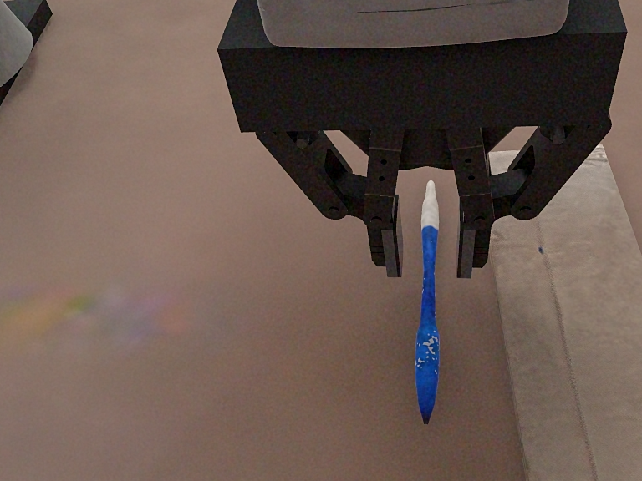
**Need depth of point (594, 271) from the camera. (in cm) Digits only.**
32.5

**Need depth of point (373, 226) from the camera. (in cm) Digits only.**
29.5

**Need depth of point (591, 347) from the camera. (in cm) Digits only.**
29.8

